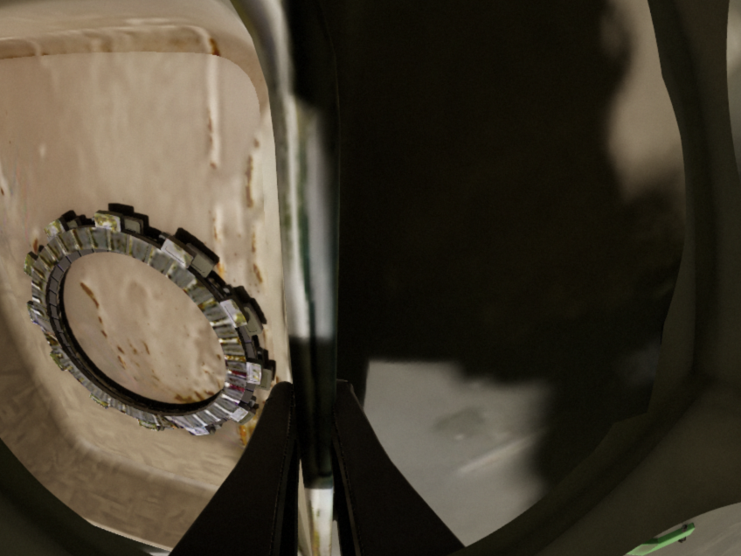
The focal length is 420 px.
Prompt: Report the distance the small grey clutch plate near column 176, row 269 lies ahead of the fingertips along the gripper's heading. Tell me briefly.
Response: Looks like 5.1 cm.

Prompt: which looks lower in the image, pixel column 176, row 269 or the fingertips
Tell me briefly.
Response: In the image, the fingertips appear lower than pixel column 176, row 269.

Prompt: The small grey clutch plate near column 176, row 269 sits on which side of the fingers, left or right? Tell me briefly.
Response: Left.

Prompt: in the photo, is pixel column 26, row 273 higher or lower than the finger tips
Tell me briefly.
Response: In the photo, pixel column 26, row 273 appears higher than the finger tips.

